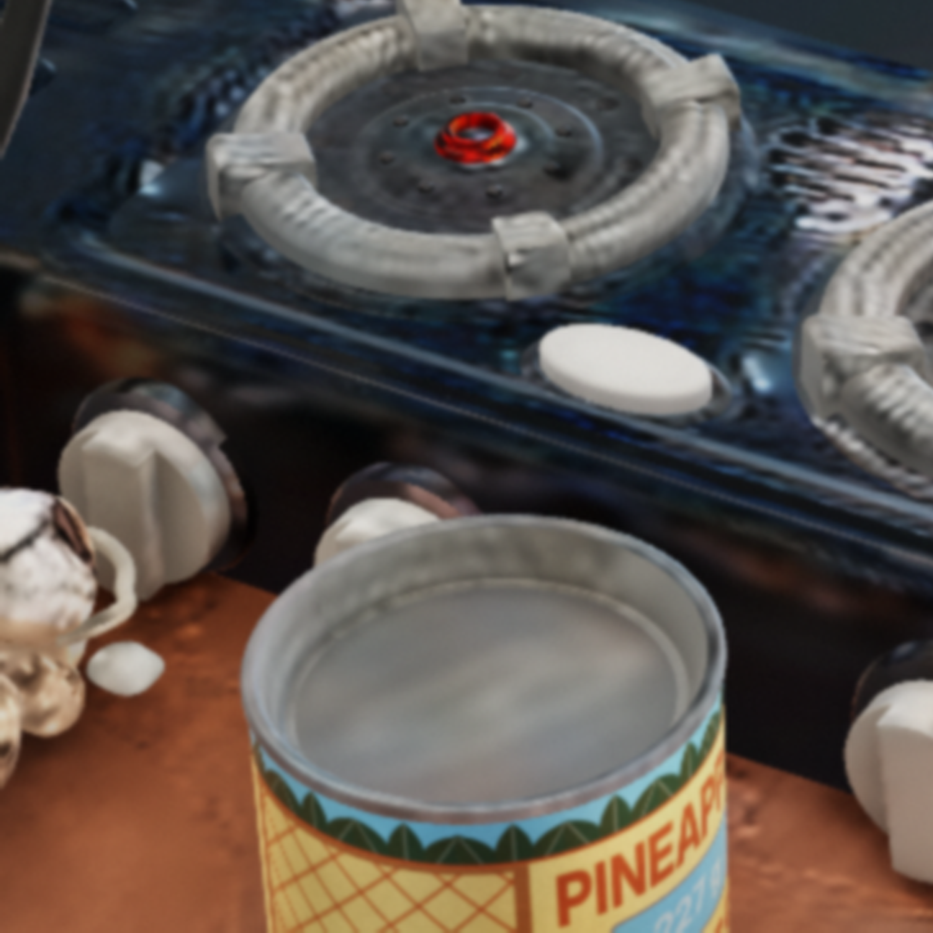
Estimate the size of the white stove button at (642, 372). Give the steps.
Physical span ≈ 2.8 cm
Opposite edges: (539, 347), (711, 390)
Span in the image = √((711 − 539)² + (390 − 347)²) = 177 px
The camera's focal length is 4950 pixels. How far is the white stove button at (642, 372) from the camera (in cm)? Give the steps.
Distance = focal length × physical span ÷ span in the image = 4950 × 2.8 ÷ 177 = 78.3 cm
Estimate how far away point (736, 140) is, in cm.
81.0
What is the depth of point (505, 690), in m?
0.68
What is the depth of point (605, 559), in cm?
69.6
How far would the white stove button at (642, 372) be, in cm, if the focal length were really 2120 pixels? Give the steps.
Distance = focal length × physical span ÷ span in the image = 2120 × 2.8 ÷ 177 = 33.5 cm
